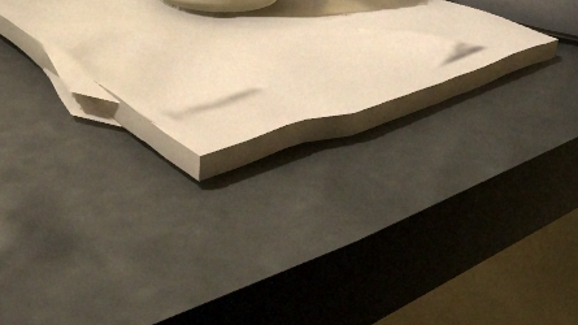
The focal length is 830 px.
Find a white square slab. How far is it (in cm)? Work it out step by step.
Position in the image: (313, 65)
Edges: (50, 80), (558, 39)
Size in pixels = √((558 − 50)² + (80 − 39)²) = 510 px
Real size ≈ 12.2 cm
Depth = focal length × real size ÷ size in pixels = 830 × 12.2 ÷ 510 = 19.9 cm
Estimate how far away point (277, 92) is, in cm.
16.7
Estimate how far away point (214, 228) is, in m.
0.135
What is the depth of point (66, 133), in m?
0.160
